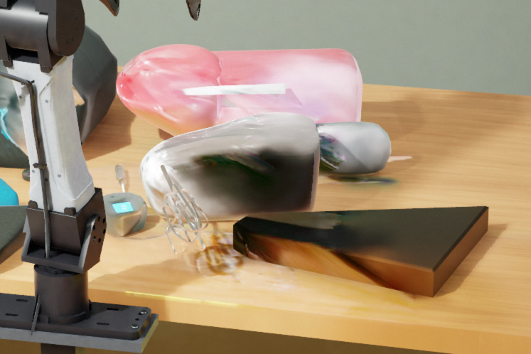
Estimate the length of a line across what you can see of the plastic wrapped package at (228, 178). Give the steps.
Actual size ≈ 22.9 cm
Edge pixels: (150, 207), (319, 146)
Size in pixels = √((319 − 150)² + (207 − 146)²) = 180 px
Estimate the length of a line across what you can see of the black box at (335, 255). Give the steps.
Actual size ≈ 26.9 cm
Edge pixels: (249, 258), (470, 251)
Size in pixels = √((470 − 249)² + (258 − 251)²) = 221 px
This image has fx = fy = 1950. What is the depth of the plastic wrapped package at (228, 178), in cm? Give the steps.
Depth = focal length × actual size / size in pixels = 1950 × 22.9 / 180 = 248.1 cm
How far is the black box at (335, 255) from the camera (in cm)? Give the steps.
Depth = focal length × actual size / size in pixels = 1950 × 26.9 / 221 = 237.4 cm
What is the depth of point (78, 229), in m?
2.196
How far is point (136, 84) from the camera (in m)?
2.688
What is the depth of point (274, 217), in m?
2.439
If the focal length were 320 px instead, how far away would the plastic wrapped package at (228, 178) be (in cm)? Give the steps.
Depth = focal length × actual size / size in pixels = 320 × 22.9 / 180 = 40.7 cm
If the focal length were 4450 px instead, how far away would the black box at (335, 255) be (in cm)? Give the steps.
Depth = focal length × actual size / size in pixels = 4450 × 26.9 / 221 = 541.7 cm
